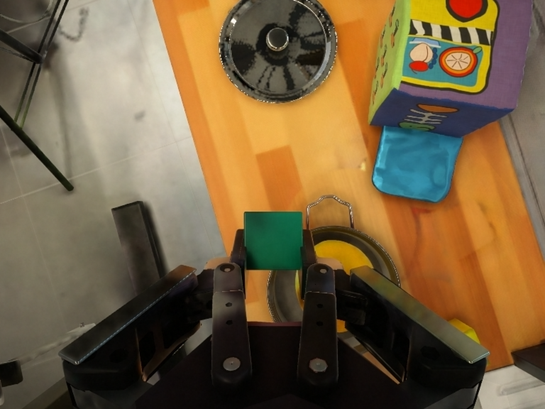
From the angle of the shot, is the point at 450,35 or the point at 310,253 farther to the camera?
the point at 450,35

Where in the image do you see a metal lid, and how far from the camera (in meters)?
(287, 33), 0.295 meters

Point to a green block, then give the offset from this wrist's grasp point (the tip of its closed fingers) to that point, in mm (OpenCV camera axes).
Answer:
(282,246), offset (4, -3, -25)

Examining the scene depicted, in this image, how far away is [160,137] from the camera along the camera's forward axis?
0.894 m

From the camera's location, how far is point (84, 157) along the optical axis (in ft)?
2.947

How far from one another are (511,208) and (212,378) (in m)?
0.291

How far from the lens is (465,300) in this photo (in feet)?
0.978

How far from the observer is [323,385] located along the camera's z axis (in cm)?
10.2

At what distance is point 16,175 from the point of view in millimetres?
903

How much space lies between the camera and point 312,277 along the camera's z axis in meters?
0.153

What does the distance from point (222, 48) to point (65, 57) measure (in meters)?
0.798

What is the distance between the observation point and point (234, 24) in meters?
0.309

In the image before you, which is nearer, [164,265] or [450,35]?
[450,35]

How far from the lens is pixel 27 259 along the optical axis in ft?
2.940

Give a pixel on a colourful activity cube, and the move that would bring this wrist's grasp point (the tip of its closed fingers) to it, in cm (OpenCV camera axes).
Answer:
[449, 47], offset (10.7, -11.9, 1.6)

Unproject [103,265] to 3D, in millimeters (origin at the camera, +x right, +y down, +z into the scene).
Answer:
(-411, 149, 890)

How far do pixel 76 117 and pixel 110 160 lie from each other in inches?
5.37

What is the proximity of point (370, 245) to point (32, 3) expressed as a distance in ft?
3.503

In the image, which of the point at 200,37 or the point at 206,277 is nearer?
the point at 206,277

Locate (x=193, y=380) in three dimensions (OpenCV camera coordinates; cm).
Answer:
(-2.4, 5.2, 10.9)
